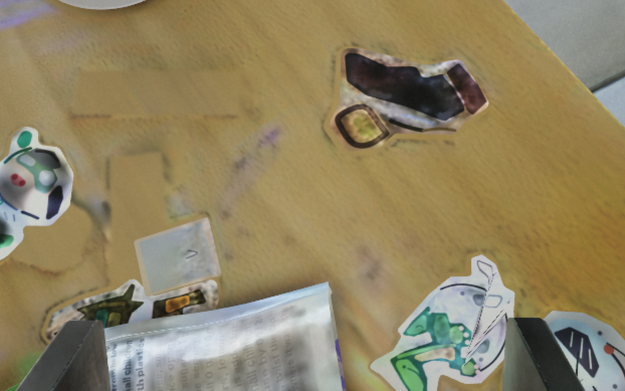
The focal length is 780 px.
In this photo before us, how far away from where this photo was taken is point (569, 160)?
32.6cm

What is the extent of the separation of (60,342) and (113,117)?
219 mm

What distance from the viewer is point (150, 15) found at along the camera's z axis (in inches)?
14.27

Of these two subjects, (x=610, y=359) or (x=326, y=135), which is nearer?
(x=610, y=359)

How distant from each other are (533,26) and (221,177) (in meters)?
0.80

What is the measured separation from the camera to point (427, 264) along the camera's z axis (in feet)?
1.02

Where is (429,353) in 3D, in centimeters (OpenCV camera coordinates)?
(4.5, 6.0, 29.8)

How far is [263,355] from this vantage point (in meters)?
0.27

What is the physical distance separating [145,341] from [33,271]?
6.1 cm

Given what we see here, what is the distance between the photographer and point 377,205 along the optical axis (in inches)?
12.67

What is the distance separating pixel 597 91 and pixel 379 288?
2.593 ft

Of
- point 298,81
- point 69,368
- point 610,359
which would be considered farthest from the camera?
point 298,81

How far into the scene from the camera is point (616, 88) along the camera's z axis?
0.99 metres

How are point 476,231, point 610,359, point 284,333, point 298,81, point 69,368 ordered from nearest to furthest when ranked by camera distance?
point 69,368, point 284,333, point 610,359, point 476,231, point 298,81

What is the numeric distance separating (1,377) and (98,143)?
0.337ft

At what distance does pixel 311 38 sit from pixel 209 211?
94 millimetres

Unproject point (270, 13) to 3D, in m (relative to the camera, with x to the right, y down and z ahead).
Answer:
(-0.019, -0.084, 0.360)

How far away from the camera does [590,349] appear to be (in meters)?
0.30

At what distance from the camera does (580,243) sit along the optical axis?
0.31 metres

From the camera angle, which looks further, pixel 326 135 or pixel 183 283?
pixel 326 135

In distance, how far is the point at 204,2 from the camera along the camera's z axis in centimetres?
36.4

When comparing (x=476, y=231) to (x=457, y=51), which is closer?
(x=476, y=231)

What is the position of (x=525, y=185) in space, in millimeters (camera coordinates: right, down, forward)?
(89, -4, 323)
